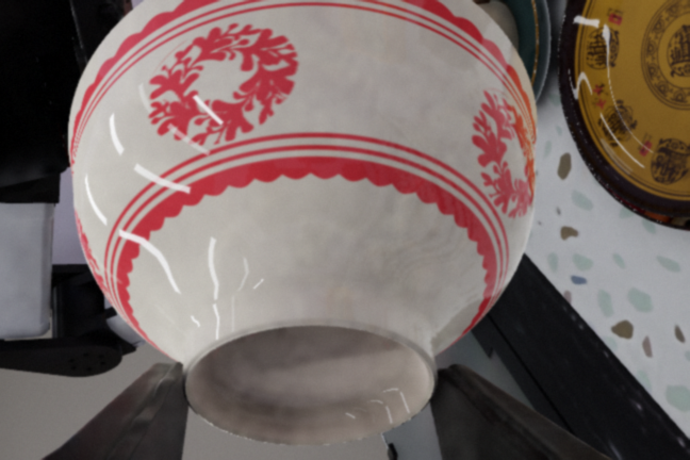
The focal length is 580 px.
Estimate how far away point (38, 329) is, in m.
0.50
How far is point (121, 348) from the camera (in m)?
0.56
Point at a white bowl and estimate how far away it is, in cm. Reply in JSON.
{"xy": [282, 180], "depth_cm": 9.5}
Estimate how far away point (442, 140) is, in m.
0.10
